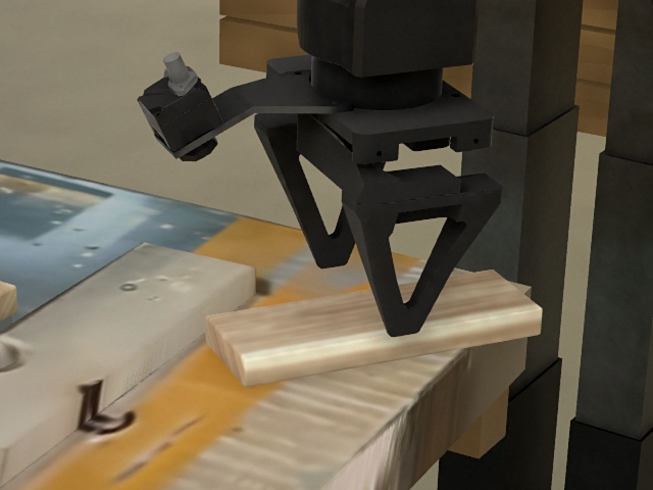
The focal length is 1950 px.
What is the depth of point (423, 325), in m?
0.876
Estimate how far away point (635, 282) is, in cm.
121.3
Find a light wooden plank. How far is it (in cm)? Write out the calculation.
Position in the image: (471, 306)
Opposite edges: (215, 353), (533, 301)
Apparent size = √((533 − 215)² + (353 − 301)²) = 322 px
True size ≈ 15.2 cm
Depth = focal length × true size ÷ apparent size = 1950 × 15.2 ÷ 322 = 92.0 cm
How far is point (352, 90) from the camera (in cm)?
82.1
